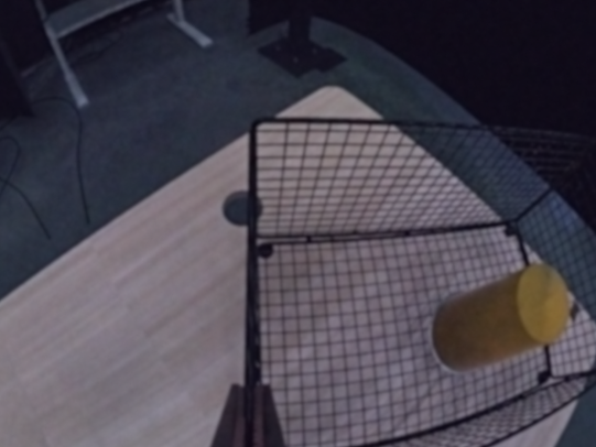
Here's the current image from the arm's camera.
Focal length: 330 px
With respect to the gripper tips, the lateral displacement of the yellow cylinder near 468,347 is 16.9cm right.
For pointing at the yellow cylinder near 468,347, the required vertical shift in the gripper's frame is down.
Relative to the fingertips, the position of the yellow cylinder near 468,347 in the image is higher.
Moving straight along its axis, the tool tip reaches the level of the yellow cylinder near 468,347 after 7.2cm.
